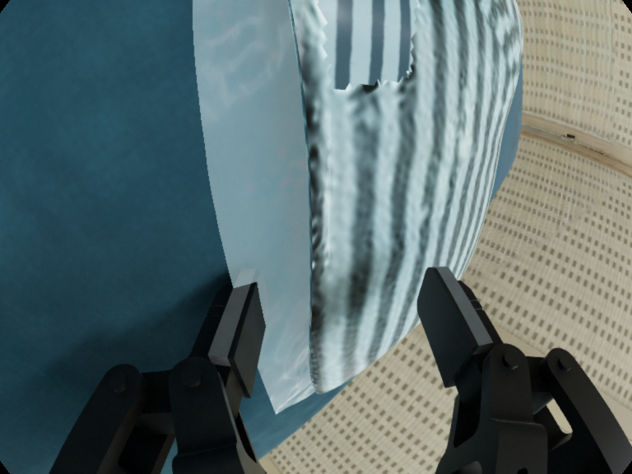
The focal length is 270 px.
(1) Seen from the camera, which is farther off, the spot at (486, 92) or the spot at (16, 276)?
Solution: The spot at (486, 92).
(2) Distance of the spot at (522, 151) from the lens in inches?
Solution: 17.3 inches.
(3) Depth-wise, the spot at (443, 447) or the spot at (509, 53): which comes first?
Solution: The spot at (509, 53).
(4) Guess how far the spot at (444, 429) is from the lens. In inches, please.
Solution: 11.8 inches.
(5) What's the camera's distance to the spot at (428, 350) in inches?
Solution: 14.6 inches.
